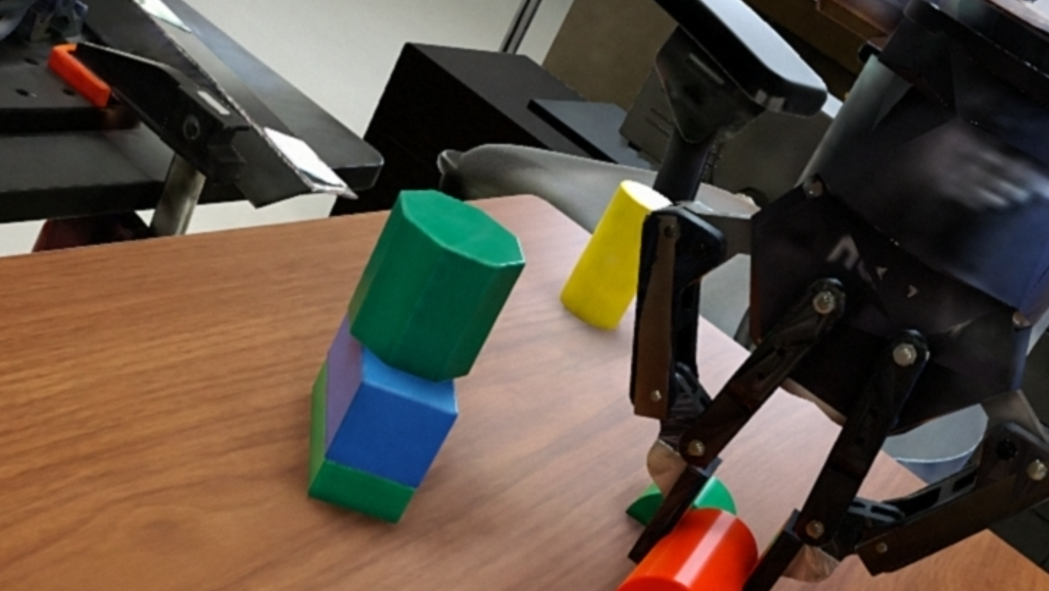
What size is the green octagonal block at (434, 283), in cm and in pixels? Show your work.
True size ≈ 5.4 cm
Opposite edges: (393, 367), (473, 206)
Apparent size = √((473 - 393)² + (367 - 206)²) = 180 px
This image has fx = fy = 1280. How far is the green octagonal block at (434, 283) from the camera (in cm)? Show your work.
Distance from the camera = focal length · true size / apparent size = 1280 · 5.4 / 180 = 38.4 cm
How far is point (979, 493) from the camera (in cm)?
34.7
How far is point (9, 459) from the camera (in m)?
0.324
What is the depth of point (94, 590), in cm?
30.3
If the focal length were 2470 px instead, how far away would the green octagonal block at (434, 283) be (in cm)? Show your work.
Distance from the camera = focal length · true size / apparent size = 2470 · 5.4 / 180 = 74.1 cm
